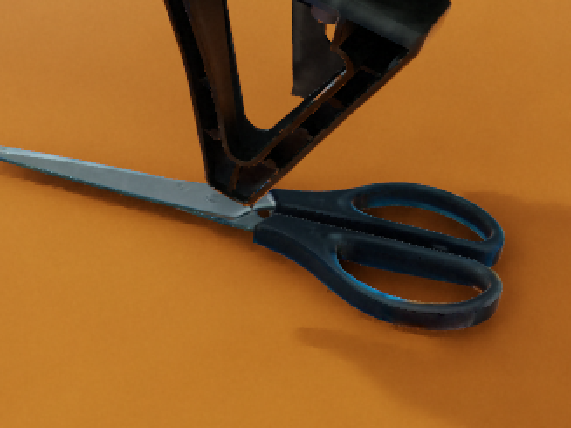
1. Which one is deeper in the image, point (336, 11) or the black handled scissors located at (325, 236)?
The black handled scissors located at (325, 236)
2. Depth estimate for point (521, 317), please. Measure in metres. Roughly is fine.
0.28m
3. Looking at this photo, what's the depth of point (30, 280), in metres? Roughly is fine.
0.27m
4. For this image, determine the depth of point (556, 355). Measure in metres. Roughly is fine.
0.27m
5. Point (456, 315) vs point (500, 9): is the first one nearer the camera?
Yes
6. Work out how far point (292, 236) is from the camera's viewpoint. Measure in metres. Roughly is fine.
0.28m
